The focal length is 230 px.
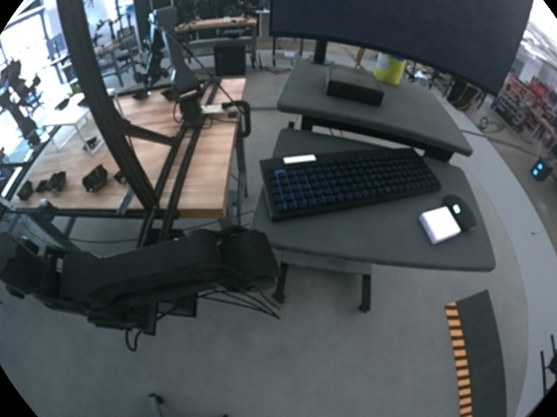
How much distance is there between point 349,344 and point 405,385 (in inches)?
17.00

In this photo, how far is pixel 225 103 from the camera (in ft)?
2.353

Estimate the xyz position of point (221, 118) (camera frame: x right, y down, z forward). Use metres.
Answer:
(-0.202, -0.317, 0.735)

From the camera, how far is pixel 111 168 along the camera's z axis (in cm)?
58.1

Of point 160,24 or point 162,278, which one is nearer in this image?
point 162,278

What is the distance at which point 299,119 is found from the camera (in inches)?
82.31

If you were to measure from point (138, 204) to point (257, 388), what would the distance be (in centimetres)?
96.3

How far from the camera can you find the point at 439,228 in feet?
1.290

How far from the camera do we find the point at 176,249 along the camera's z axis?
22.8 cm

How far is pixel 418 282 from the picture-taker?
1163mm

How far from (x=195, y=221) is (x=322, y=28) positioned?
1268 mm

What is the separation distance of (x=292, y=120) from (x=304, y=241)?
75.58 inches

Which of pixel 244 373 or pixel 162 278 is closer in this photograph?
pixel 162 278

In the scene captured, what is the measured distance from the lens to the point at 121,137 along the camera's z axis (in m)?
0.337

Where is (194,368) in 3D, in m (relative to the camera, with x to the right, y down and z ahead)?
(-0.418, 0.797, 0.871)

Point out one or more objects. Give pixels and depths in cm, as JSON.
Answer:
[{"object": "keyboard", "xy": [351, 180], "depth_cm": 44.4}, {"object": "mouse", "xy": [455, 206], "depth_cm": 41.4}, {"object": "white perforated shelf stand", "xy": [83, 111], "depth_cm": 53.4}, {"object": "white square block", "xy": [434, 226], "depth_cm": 39.5}]

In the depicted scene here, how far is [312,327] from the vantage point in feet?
3.390

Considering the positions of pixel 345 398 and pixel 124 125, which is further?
pixel 345 398
